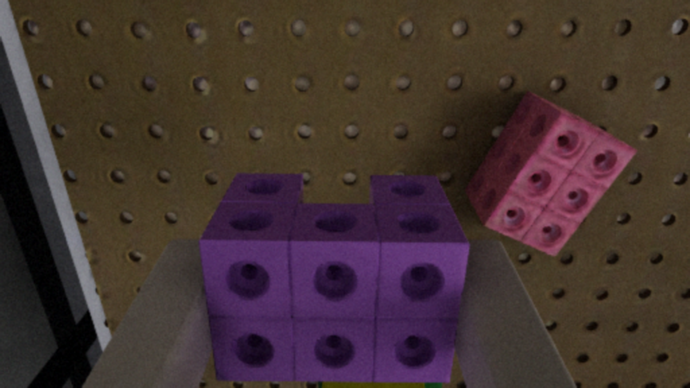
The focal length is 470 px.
Which one is more in the foreground, the purple block at 302,276 or the pink block at 550,142? The purple block.
the camera and pixel 342,27 less than 100 millimeters apart? (yes/no) No.
Please report the distance between the lens and pixel 41,275. In millimetres, please. About 1397 millimeters.
what is distance between the purple block at 302,276 and the pink block at 550,142
In millimetres, please. About 142 millimeters.
which is nearer, pixel 324,18 or pixel 244,252 Pixel 244,252.
Could you estimate how far pixel 120,155 is from the camera? In millimetres, please. About 248 millimeters.
Pixel 624,89 and pixel 11,142: which of them is farther from the lens? Pixel 11,142.
In three-dimensional space, how far apart are pixel 41,275 and pixel 324,18? In millimetres, please. About 1520 millimeters.
